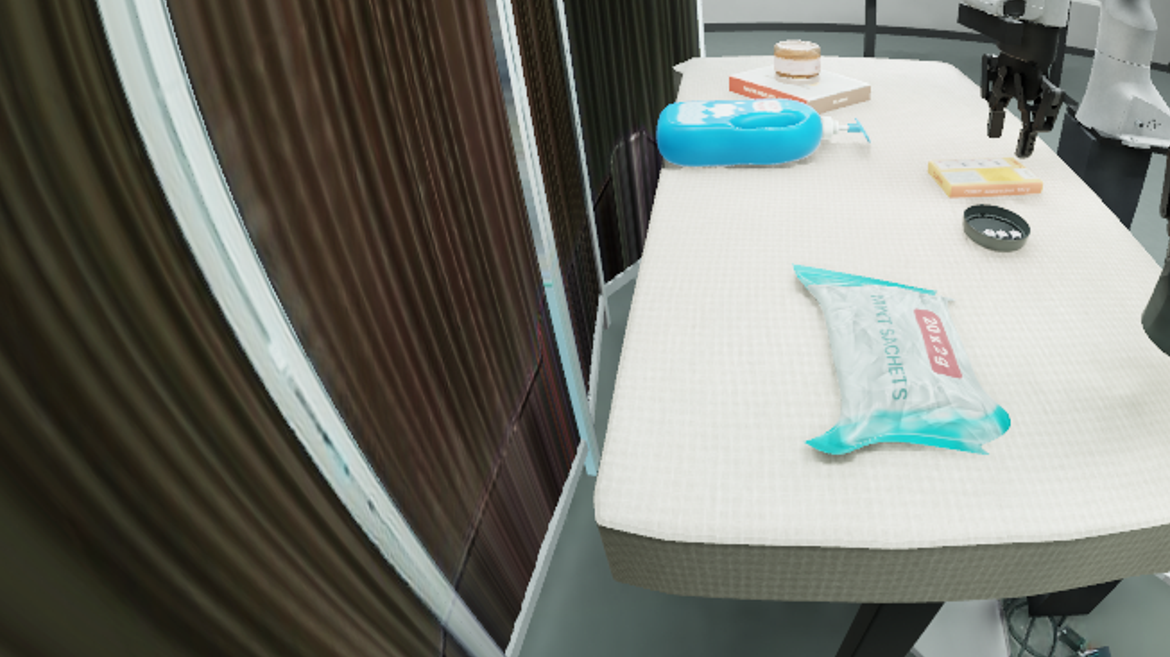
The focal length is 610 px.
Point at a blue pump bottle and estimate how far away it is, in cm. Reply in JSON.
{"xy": [765, 131], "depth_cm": 73.5}
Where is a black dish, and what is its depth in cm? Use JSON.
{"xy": [975, 224], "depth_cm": 61.1}
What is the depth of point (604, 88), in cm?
141.4
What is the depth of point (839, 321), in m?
0.483
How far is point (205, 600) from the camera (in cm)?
20.4
